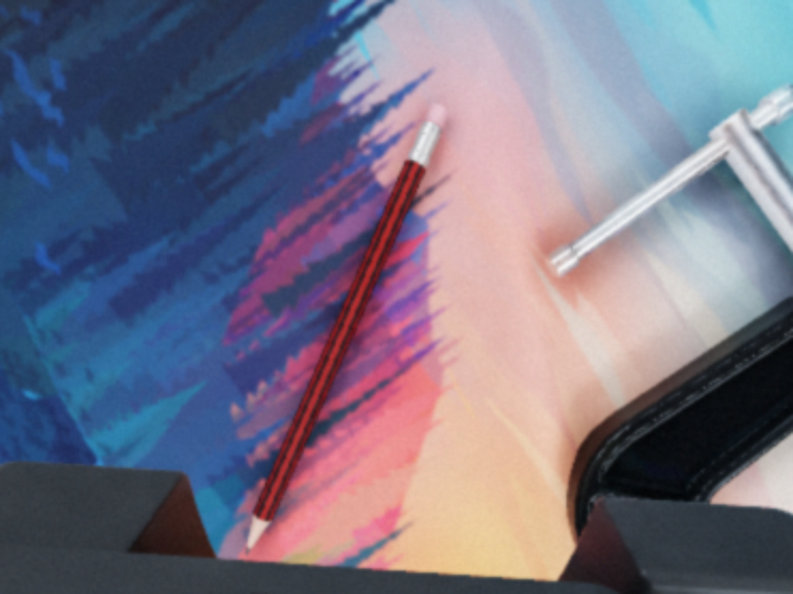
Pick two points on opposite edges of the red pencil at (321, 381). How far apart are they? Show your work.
True size: about 18.8 cm
Edges: (246, 555), (441, 105)
Size in pixels = sqrt((441 - 246)^2 + (555 - 105)^2) = 490 px
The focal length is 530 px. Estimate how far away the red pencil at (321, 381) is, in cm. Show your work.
Distance from the camera = focal length * true size / size in pixels = 530 * 18.8 / 490 = 20.3 cm
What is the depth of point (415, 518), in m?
0.214
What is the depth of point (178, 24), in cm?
20.1
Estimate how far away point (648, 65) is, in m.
0.195
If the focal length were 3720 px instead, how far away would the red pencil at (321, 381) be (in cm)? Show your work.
Distance from the camera = focal length * true size / size in pixels = 3720 * 18.8 / 490 = 142.7 cm
